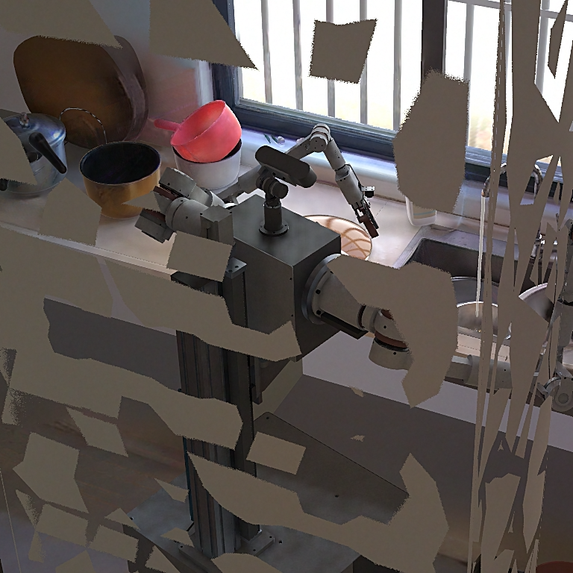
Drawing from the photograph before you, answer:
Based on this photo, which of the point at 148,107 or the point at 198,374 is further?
the point at 148,107

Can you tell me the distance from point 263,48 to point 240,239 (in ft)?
4.357

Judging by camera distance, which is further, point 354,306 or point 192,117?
point 192,117

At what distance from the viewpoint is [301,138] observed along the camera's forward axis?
442.7cm

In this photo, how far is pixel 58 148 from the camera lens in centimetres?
437.9

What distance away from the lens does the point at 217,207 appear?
3.181 metres

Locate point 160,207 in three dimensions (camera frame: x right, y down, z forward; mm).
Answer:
(-306, -192, 3558)

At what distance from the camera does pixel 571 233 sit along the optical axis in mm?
3242

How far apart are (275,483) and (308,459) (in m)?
0.126

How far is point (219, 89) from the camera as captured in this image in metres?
4.472

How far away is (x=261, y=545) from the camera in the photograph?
3.698 m

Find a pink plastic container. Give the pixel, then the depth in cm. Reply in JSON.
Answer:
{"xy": [189, 136], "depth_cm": 444.9}

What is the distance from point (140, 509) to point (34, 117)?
130.6 centimetres

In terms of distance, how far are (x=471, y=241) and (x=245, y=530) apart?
107.4 cm

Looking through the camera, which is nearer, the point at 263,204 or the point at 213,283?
the point at 213,283

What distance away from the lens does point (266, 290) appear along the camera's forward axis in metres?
3.327

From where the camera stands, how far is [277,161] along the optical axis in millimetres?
3276

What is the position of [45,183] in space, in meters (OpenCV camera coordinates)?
(-0.723, -0.308, 4.391)
